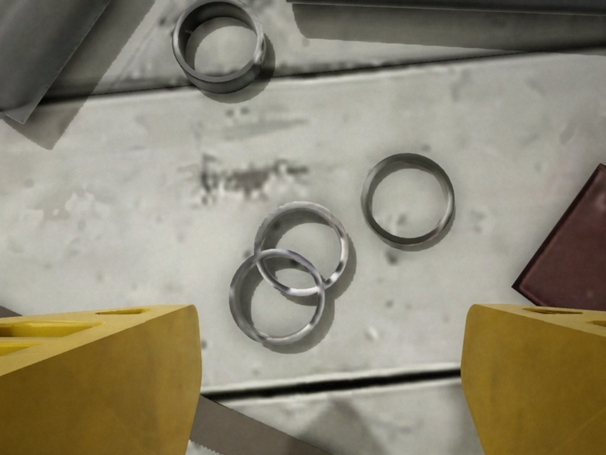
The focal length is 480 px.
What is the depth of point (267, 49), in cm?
16.1
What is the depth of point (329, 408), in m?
0.15
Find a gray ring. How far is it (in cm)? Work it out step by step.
Position in the image: (183, 35)
Edge pixels: (172, 47), (266, 47)
Size in pixels = 266 − 172 = 94 px
Real size ≈ 3.0 cm
Depth = focal length × real size / size in pixels = 480 × 3.0 / 94 = 15.3 cm
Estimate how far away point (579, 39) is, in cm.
16.0
